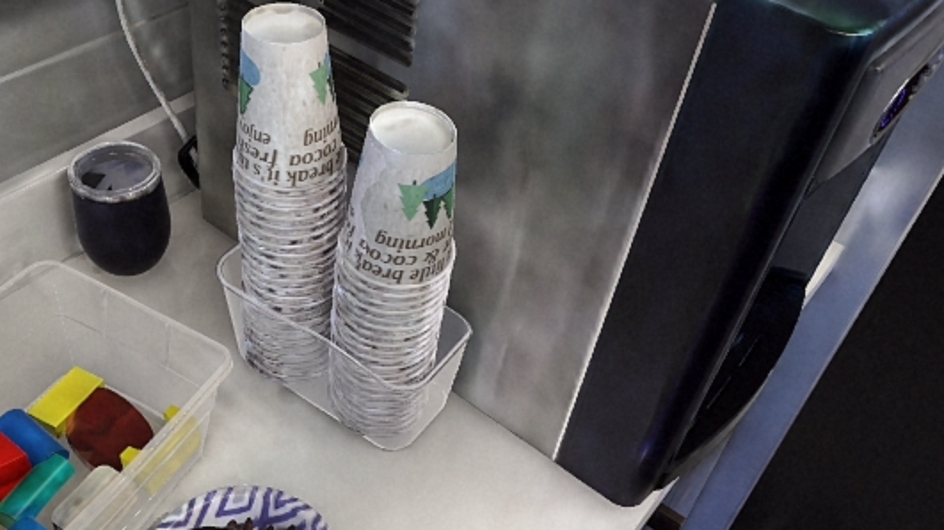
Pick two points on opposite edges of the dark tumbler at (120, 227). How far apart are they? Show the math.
Physical span ≈ 8.6 cm
Endpoints: (76, 234), (170, 221)
Apparent span = √((170 − 76)² + (234 − 221)²) = 95 px
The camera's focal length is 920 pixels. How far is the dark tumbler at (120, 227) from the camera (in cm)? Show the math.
Distance = focal length × physical span ÷ apparent span = 920 × 8.6 ÷ 95 = 83.3 cm
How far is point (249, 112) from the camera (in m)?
0.662
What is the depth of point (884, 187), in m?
1.001
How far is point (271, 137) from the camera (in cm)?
66.4
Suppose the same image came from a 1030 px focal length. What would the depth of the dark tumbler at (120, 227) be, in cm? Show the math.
Distance = focal length × physical span ÷ apparent span = 1030 × 8.6 ÷ 95 = 93.2 cm
